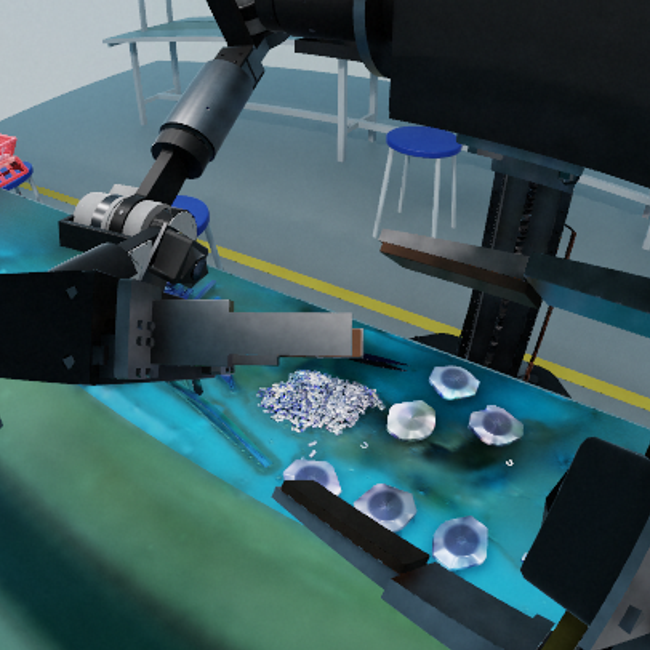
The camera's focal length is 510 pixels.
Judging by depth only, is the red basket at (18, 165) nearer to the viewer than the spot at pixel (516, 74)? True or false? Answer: False
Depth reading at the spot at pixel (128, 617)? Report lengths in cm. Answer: 36.0
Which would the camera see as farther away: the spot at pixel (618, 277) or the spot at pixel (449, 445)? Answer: spot at pixel (449, 445)
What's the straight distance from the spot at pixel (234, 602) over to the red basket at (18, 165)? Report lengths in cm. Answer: 114.2
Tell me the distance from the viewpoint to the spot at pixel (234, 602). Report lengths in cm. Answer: 37.7
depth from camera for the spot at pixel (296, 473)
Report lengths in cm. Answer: 46.4
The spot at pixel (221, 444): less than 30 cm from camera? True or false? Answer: False
